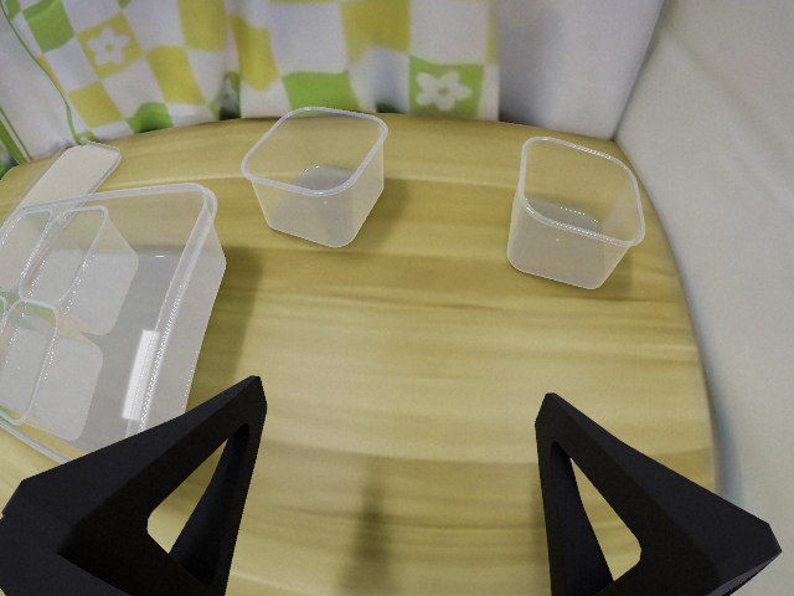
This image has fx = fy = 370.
How far ahead, along the approach direction, is the clear container at (71, 248) from the gripper fingers in centimetres? Just the number. 14.0
Estimate the left/right move needed to align the gripper with the spot at pixel (748, 409). Give it in centimetres. Just the number. Use signs: + is left. -23.3
The gripper needs to line up with the clear container at (71, 248); what side-to-side move does that take in centimetres? Just the number. Count left as positive. 30.0
Estimate the distance between the fingertips and the spot at pixel (634, 1). Give it in centimetres. Just the number. 36.7
What is the forward (approach-axis) distance from the jaw tips to the spot at pixel (748, 409) in centimetres? Just the number. 3.9
Give the lateral move that would center the gripper on the spot at pixel (776, 224). Give it in centimetres. Just the number. Positive means left. -24.2
in gripper frame, up/down to the spot at pixel (748, 409) in centimetres? Just the number. Count down as positive. 6.5
Moving forward 22 cm along where it's aimed, does the hand stay short of the spot at pixel (776, 224)? nope
